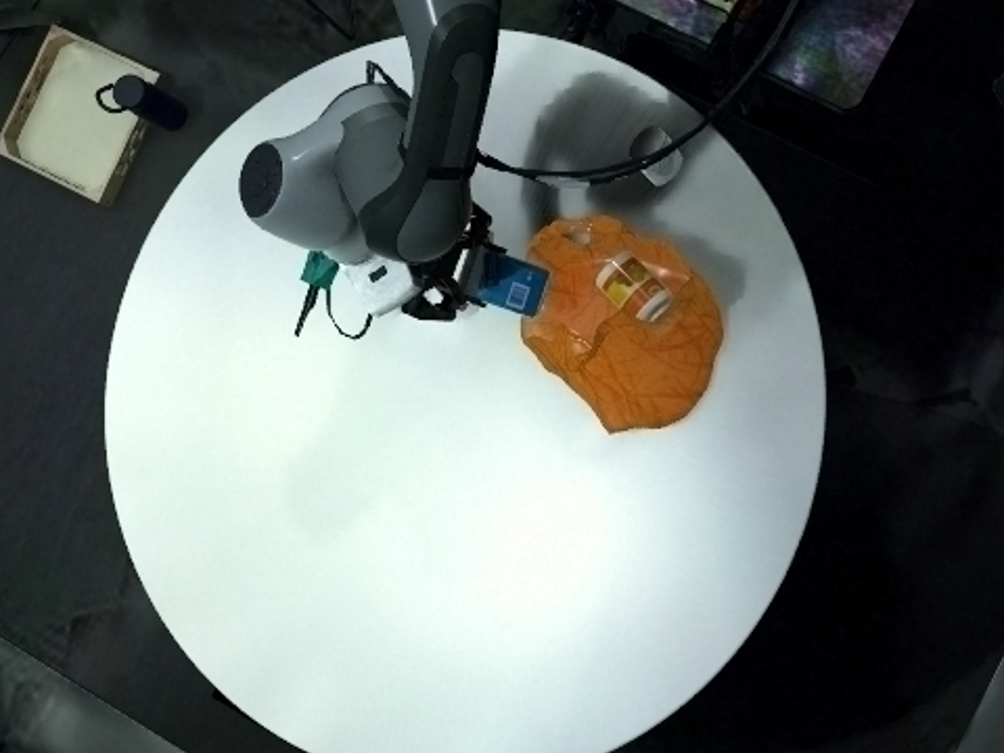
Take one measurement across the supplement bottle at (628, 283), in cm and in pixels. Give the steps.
Actual size ≈ 7.7 cm
Opposite edges: (608, 263), (656, 311)
Apparent size = √((656 − 608)² + (311 − 263)²) = 68 px
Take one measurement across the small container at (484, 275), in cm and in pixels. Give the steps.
Actual size ≈ 9.6 cm
Opposite edges: (462, 267), (545, 295)
Apparent size = √((545 − 462)² + (295 − 267)²) = 88 px
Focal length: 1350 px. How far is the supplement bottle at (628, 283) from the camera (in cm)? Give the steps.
Depth = focal length × actual size ÷ apparent size = 1350 × 7.7 ÷ 68 = 152.9 cm
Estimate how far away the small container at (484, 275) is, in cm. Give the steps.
Depth = focal length × actual size ÷ apparent size = 1350 × 9.6 ÷ 88 = 147.3 cm
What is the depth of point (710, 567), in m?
1.52
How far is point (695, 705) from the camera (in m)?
2.54
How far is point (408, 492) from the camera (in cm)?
161.2
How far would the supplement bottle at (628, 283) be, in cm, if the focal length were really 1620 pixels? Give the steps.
Depth = focal length × actual size ÷ apparent size = 1620 × 7.7 ÷ 68 = 183.4 cm
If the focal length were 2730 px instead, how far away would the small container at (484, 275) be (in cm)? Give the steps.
Depth = focal length × actual size ÷ apparent size = 2730 × 9.6 ÷ 88 = 297.8 cm
